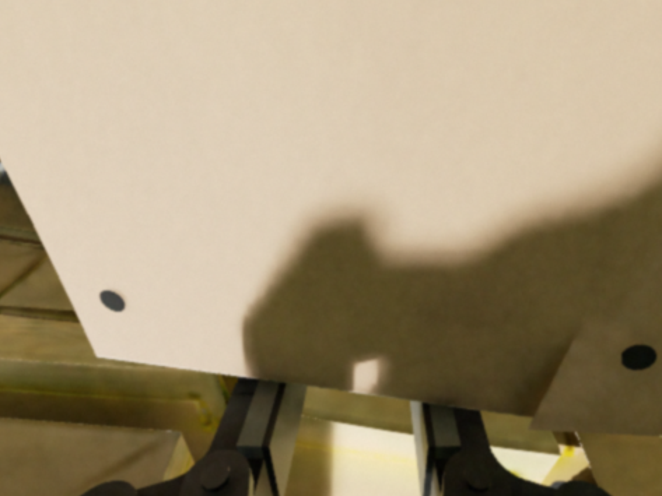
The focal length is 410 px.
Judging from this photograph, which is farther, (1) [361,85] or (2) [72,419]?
(2) [72,419]

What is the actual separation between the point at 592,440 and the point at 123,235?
0.606 feet

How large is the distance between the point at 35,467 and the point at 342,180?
0.536ft

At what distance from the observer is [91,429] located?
169 millimetres

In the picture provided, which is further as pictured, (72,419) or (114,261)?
(72,419)

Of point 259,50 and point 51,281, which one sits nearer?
point 259,50

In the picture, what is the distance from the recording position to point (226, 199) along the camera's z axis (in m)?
0.077

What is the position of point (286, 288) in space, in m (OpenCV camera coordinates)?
(-0.009, 0.008, 0.084)

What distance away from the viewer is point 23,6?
67mm

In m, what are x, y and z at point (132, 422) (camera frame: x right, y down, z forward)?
(-0.098, 0.087, 0.219)

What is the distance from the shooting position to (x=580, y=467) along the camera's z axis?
0.599 feet

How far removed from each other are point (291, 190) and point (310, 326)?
1.19 inches

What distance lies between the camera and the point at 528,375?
0.079 m

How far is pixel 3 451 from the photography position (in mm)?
164

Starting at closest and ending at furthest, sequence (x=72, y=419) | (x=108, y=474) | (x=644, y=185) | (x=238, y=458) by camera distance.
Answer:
1. (x=644, y=185)
2. (x=238, y=458)
3. (x=108, y=474)
4. (x=72, y=419)

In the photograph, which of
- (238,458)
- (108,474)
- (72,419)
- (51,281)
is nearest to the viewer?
(238,458)

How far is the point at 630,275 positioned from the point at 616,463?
13.1 centimetres

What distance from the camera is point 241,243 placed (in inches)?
3.20

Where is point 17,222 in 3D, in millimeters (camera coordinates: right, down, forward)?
(-235, -19, 342)

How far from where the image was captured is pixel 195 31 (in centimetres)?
6.3

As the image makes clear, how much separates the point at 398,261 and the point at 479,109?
1.16 inches

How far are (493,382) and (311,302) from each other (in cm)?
4.1

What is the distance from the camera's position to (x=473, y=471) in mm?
73
